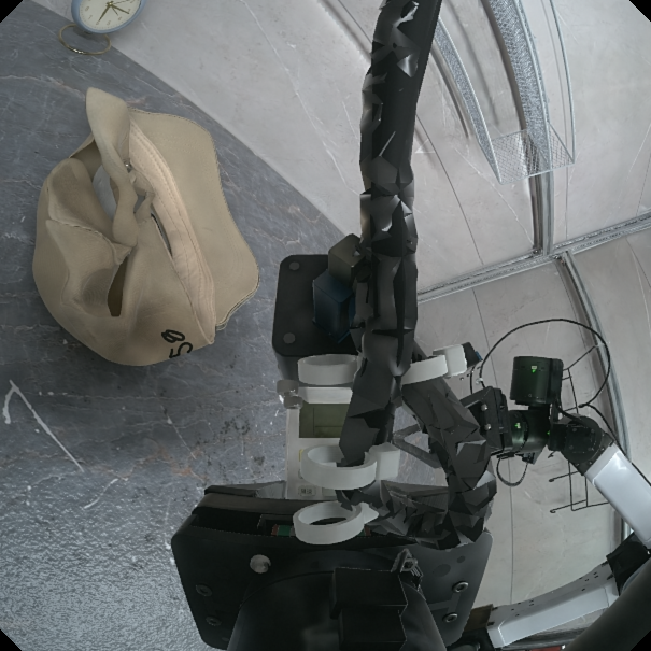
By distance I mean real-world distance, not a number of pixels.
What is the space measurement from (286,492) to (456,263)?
0.73 meters

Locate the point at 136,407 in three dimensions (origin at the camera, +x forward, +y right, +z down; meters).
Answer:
(0.179, -0.131, 0.056)

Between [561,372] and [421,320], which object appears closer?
[561,372]

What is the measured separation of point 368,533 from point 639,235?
100.4 centimetres

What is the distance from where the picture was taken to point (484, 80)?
30.0 cm

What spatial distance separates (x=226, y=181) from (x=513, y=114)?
452 millimetres

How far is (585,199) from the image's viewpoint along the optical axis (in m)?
0.48

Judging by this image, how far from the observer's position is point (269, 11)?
0.728 ft

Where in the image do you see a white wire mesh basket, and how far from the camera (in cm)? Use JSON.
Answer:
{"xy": [441, 25], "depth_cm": 16.6}

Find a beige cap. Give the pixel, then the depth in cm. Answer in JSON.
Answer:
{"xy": [160, 216], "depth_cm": 22.2}

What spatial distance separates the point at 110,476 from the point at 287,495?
117mm

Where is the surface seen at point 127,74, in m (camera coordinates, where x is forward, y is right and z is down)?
(0.212, -0.225, -0.285)

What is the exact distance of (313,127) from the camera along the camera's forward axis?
0.39 metres

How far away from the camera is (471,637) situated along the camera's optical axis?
24.4 cm

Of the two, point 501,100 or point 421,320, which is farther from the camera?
point 421,320

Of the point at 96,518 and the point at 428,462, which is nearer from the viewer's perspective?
the point at 96,518

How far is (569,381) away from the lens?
1.861ft

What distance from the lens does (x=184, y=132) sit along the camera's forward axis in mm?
201

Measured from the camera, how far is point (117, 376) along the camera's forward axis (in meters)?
0.17
